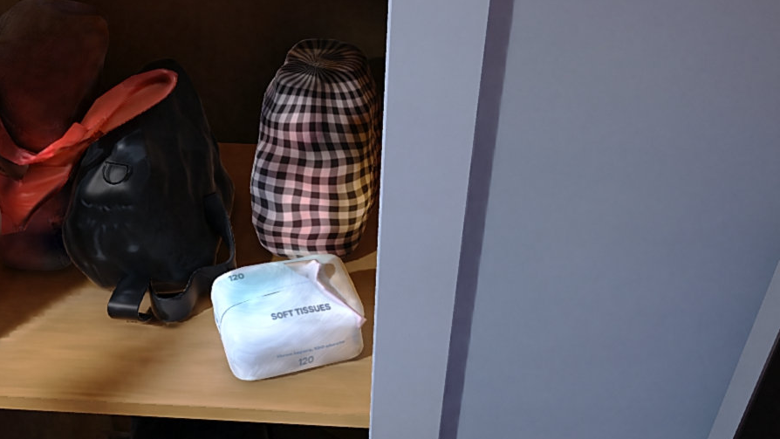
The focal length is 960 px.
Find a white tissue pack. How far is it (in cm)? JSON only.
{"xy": [269, 316], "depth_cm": 93.8}
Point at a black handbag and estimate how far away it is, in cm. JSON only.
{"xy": [169, 165], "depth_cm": 100.3}
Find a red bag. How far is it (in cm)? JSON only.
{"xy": [0, 133], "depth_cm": 92.9}
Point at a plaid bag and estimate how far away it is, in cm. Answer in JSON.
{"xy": [323, 126], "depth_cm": 101.4}
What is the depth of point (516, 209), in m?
0.645
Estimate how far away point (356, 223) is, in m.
1.066
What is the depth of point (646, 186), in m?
0.627
